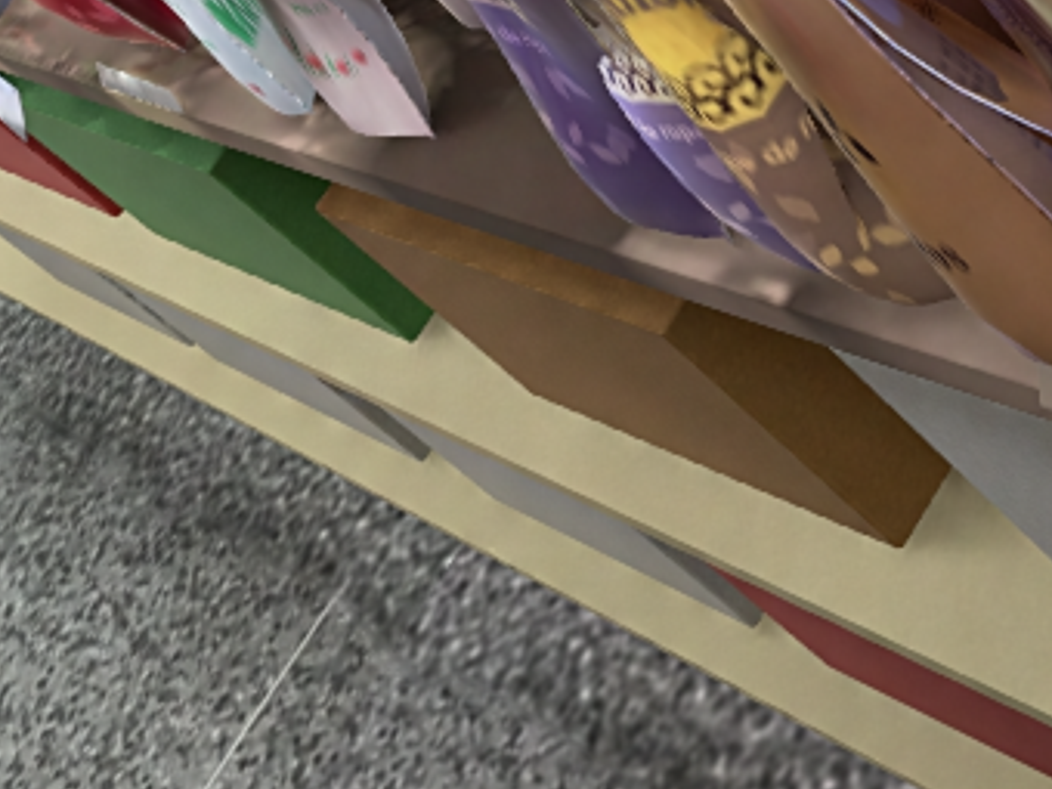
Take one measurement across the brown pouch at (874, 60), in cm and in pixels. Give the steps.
Physical size ≈ 3.5 cm
Edges: (814, 111), (924, 20)
Apparent size = √((924 − 814)² + (111 − 20)²) = 143 px
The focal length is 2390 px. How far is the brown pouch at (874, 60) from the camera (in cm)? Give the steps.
Distance from the camera = focal length × physical size / apparent size = 2390 × 3.5 / 143 = 58.5 cm
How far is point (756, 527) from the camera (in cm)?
118.6
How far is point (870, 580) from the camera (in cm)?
111.6
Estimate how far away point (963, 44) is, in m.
0.583
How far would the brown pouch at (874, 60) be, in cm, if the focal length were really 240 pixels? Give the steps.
Distance from the camera = focal length × physical size / apparent size = 240 × 3.5 / 143 = 5.9 cm
